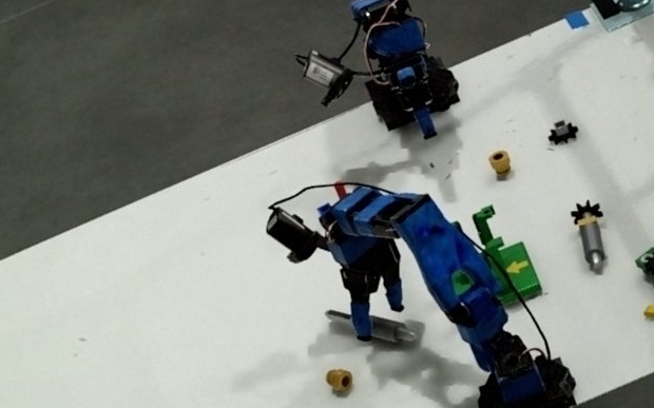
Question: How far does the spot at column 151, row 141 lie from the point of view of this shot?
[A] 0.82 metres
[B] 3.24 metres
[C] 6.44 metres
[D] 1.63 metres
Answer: C

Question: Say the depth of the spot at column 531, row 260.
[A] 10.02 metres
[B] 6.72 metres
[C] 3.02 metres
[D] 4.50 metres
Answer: D

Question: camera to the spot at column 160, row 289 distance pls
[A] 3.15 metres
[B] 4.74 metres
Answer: B

